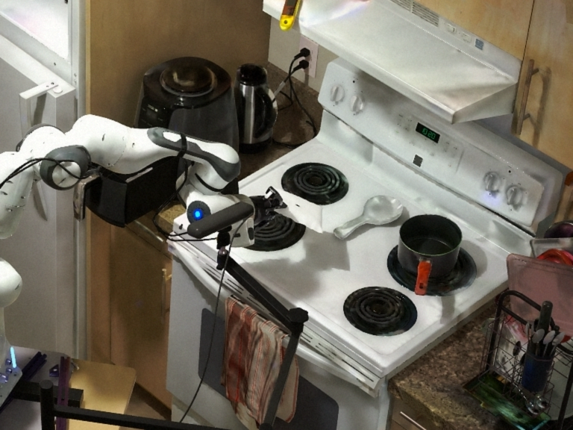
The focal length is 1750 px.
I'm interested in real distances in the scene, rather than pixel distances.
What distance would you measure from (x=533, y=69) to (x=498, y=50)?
10.8cm

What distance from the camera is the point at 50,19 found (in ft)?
15.822

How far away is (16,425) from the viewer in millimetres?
4266

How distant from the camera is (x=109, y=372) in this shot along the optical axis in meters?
4.437

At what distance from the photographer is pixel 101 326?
5278 millimetres

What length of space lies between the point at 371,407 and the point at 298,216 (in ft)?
1.714

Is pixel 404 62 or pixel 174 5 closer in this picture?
pixel 404 62

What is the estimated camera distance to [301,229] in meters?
4.712

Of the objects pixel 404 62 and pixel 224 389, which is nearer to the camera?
pixel 404 62

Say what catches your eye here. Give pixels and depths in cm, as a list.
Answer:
- saucepan (421, 245): 467.1 cm

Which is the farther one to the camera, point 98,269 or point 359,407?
point 98,269

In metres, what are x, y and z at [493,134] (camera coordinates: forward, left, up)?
(4.659, -0.550, 0.215)

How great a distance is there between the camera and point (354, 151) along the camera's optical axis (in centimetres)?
496.0

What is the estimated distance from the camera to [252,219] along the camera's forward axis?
431.7cm

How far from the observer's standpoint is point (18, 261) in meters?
5.168

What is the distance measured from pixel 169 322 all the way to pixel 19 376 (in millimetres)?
695

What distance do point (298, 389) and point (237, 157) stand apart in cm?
72.6

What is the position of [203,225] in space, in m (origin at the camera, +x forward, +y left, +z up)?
(4.056, 0.193, -0.023)
